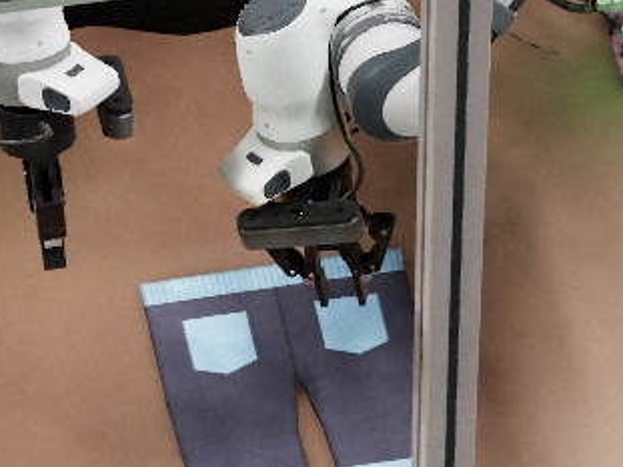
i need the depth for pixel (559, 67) Approximately 4.21 meters.
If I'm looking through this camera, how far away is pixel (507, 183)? It's about 4.09 meters away.
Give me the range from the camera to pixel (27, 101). Looks like 3.57 meters.
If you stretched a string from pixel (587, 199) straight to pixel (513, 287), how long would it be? They're about 0.15 meters apart.
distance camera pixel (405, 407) Close to 3.86 meters.
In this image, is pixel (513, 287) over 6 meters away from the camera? Nope.
